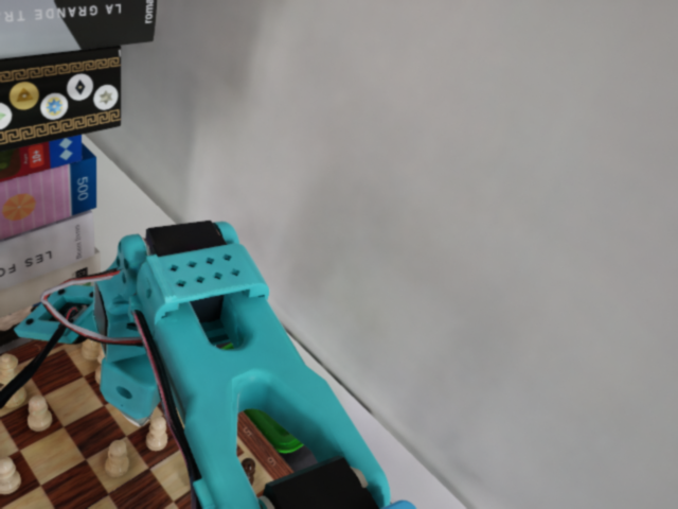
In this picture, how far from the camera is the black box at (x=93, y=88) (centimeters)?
It's about 33.1 centimetres away.

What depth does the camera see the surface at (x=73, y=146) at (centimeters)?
The surface at (x=73, y=146) sits about 41.7 centimetres away.

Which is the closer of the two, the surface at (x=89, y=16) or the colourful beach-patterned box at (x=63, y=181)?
The surface at (x=89, y=16) is nearer the lens.

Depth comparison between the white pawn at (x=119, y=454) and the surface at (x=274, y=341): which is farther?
Looks like the white pawn at (x=119, y=454).

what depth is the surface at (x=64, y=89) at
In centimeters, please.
About 31.9 centimetres from the camera.

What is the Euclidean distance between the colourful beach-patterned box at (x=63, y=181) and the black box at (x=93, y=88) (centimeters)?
roughly 12.5 centimetres

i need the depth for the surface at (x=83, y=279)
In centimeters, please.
I'd say 25.3 centimetres.

